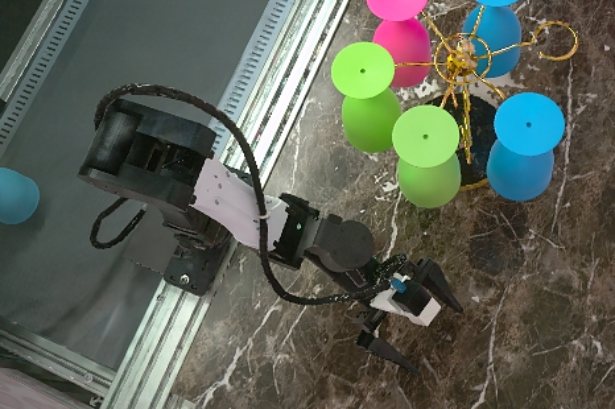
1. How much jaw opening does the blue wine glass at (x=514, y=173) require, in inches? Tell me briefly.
I'd estimate 3 inches.
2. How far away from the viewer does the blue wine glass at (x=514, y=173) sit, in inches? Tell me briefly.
36 inches, roughly.
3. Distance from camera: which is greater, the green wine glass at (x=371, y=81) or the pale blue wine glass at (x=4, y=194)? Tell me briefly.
The pale blue wine glass is the farther one.
